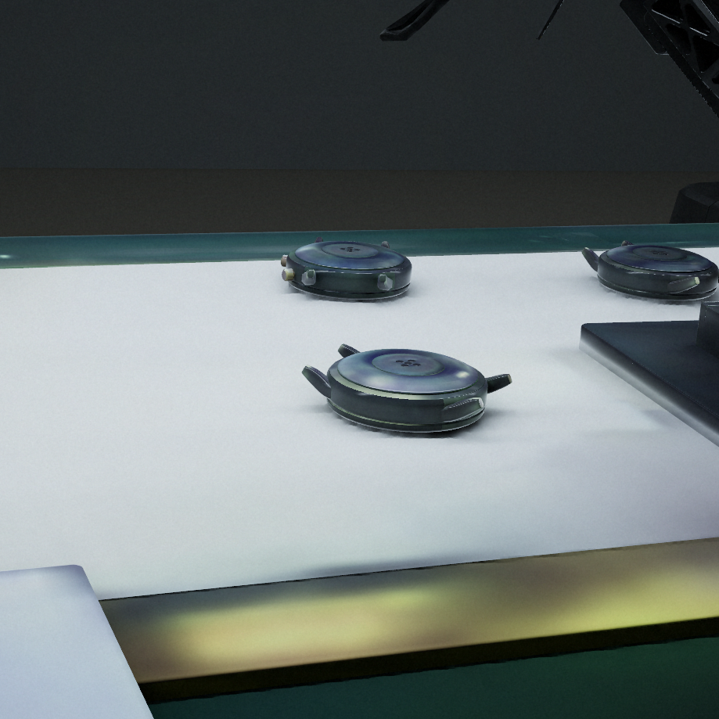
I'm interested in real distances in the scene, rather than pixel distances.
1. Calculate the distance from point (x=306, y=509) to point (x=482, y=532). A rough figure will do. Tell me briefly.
About 5 centimetres.
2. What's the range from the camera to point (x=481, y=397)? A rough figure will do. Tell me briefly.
Approximately 49 centimetres.
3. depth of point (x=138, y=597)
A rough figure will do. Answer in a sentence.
It's roughly 37 centimetres from the lens.
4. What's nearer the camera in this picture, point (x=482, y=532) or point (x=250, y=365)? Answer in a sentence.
Point (x=482, y=532) is the nearer one.
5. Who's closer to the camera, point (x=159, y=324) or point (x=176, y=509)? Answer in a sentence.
It looks like point (x=176, y=509) is nearer.
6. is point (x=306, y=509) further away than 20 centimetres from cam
yes
